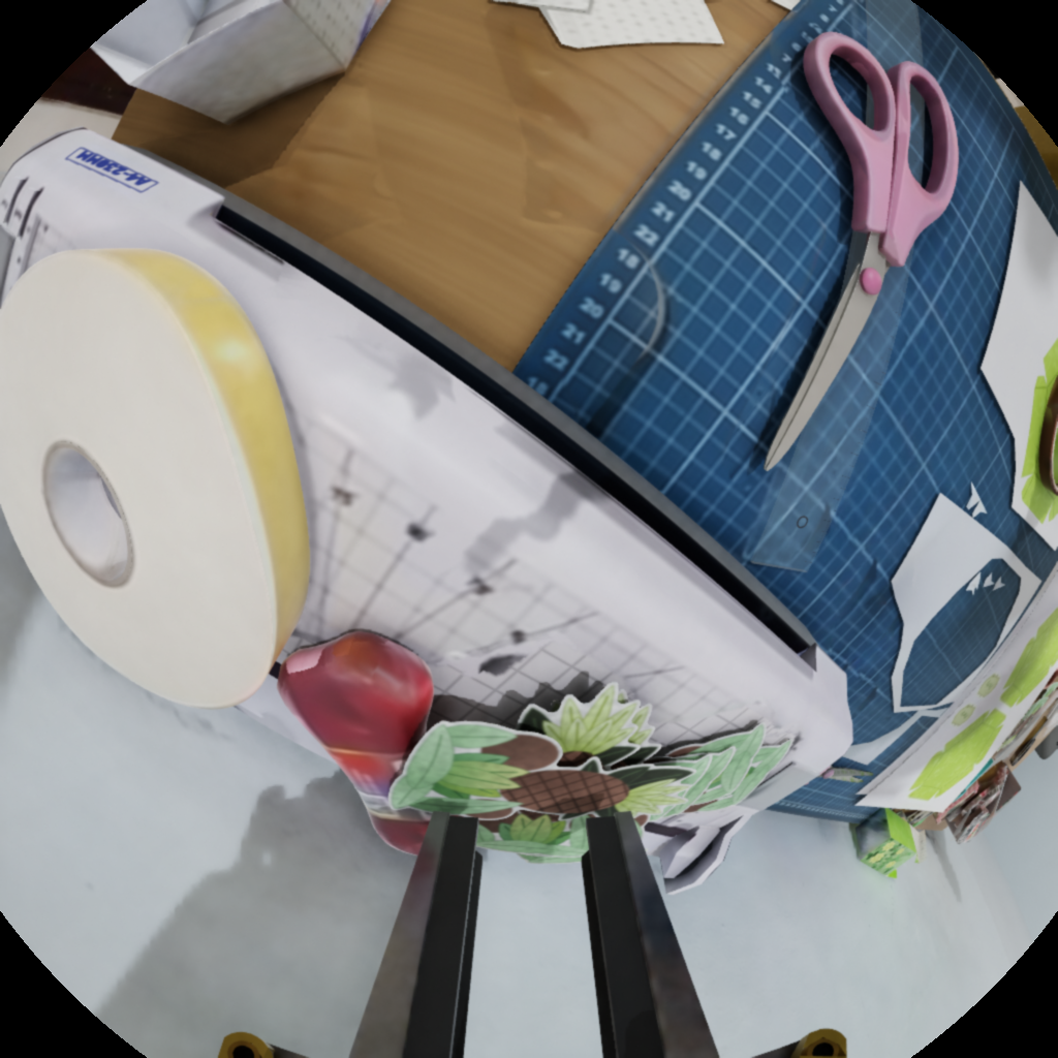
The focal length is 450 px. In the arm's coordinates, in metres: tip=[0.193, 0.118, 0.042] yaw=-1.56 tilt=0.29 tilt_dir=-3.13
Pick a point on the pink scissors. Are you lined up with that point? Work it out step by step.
Pink scissors: pixel (880, 196)
Where the gripper would land: (531, 805)
Error right in the image ≈ 0.118 m
Error up in the image ≈ 0.180 m
Image right, in the arm's axes = (cos(yaw), sin(yaw)) = (cos(-1.56), sin(-1.56)) = (0.011, -1.000)
Image up, in the arm's axes = (-sin(yaw), cos(yaw)) = (1.000, 0.011)
Move = error right × image right + error up × image up = 0.118 × (0.011, -1.000) + 0.180 × (1.000, 0.011) = (0.181, -0.116) m
New position = tip + move = (0.193, 0.118) + (0.181, -0.116) = (0.374, 0.002) m
Distance to move = √(0.181² + (-0.116)²) = 0.215 m
Lined up (within 0.02 m)? 0.215 ≥ 0.02, so no
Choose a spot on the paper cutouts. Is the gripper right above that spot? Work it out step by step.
Paper cutouts: pixel (507, 775)
Where the gripper would land: (531, 805)
Error right in the image ≈ -0.007 m
Error up in the image ≈ 0.018 m
Image right, in the arm's axes = (cos(yaw), sin(yaw)) = (cos(-1.56), sin(-1.56)) = (0.011, -1.000)
Image up, in the arm's axes = (-sin(yaw), cos(yaw)) = (1.000, 0.011)
Move = error right × image right + error up × image up = -0.007 × (0.011, -1.000) + 0.018 × (1.000, 0.011) = (0.018, 0.007) m
New position = tip + move = (0.193, 0.118) + (0.018, 0.007) = (0.211, 0.125) m
Distance to move = √(0.018² + 0.007²) = 0.019 m
Lined up (within 0.02 m)? 0.019 < 0.02, so yes
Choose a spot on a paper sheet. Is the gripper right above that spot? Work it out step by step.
Paper sheet: pixel (900, 759)
Where the gripper would land: (531, 805)
Error right in the image ≈ 0.332 m
Error up in the image ≈ -0.186 m, after correcting for the viewing angle (in raw pixels, the point is above the landing spot)
Image right, in the arm's axes = (cos(yaw), sin(yaw)) = (cos(-1.56), sin(-1.56)) = (0.011, -1.000)
Image up, in the arm's axes = (-sin(yaw), cos(yaw)) = (1.000, 0.011)
Move = error right × image right + error up × image up = 0.332 × (0.011, -1.000) + (-0.186) × (1.000, 0.011) = (-0.182, -0.334) m
New position = tip + move = (0.193, 0.118) + (-0.182, -0.334) = (0.011, -0.216) m
Distance to move = √((-0.182)² + (-0.334)²) = 0.380 m
Lined up (within 0.02 m)? 0.380 ≥ 0.02, so no
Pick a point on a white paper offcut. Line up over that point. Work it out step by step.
White paper offcut: pixel (916, 588)
Where the gripper would land: (531, 805)
Error right in the image ≈ 0.205 m
Error up in the image ≈ 0.012 m
Image right, in the arm's axes = (cos(yaw), sin(yaw)) = (cos(-1.56), sin(-1.56)) = (0.011, -1.000)
Image up, in the arm's axes = (-sin(yaw), cos(yaw)) = (1.000, 0.011)
Move = error right × image right + error up × image up = 0.205 × (0.011, -1.000) + 0.012 × (1.000, 0.011) = (0.014, -0.205) m
New position = tip + move = (0.193, 0.118) + (0.014, -0.205) = (0.207, -0.087) m
Distance to move = √(0.014² + (-0.205)²) = 0.205 m
Lined up to begin with (within 0.02 m)? 0.205 ≥ 0.02, so no
